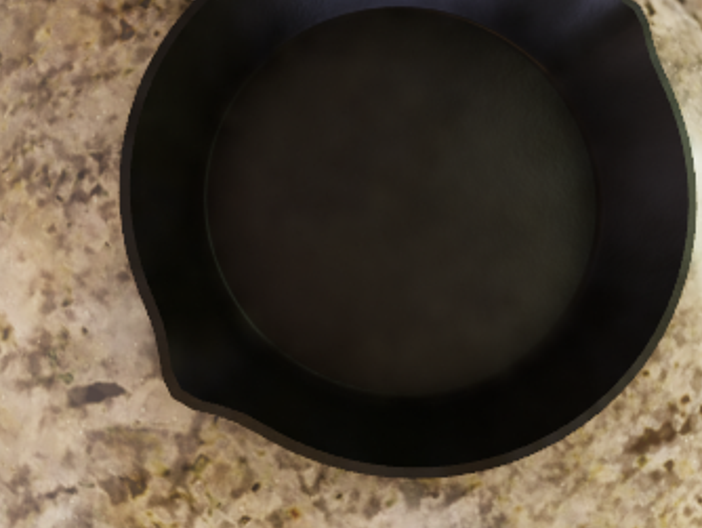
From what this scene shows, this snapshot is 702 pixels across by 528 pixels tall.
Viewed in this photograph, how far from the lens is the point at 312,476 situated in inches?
7.50

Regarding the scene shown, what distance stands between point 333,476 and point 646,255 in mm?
113

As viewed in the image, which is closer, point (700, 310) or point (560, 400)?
point (560, 400)

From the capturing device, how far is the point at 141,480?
18.7 cm

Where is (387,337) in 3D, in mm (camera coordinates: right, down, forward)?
(11, 21, 191)

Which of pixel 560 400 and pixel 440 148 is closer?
pixel 560 400

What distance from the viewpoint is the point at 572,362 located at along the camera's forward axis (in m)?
0.180

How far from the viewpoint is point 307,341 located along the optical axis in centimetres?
18.9

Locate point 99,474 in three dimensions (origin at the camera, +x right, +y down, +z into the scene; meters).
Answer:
(-0.077, 0.061, 0.186)

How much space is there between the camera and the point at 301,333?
0.621ft

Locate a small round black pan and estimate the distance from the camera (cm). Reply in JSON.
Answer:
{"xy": [444, 120], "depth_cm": 19.8}

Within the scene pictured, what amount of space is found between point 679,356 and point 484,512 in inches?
3.30

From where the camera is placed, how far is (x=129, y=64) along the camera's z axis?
19.8 cm

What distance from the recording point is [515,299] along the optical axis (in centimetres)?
19.5

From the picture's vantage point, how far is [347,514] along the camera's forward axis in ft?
0.624

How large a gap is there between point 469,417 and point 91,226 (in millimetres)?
125
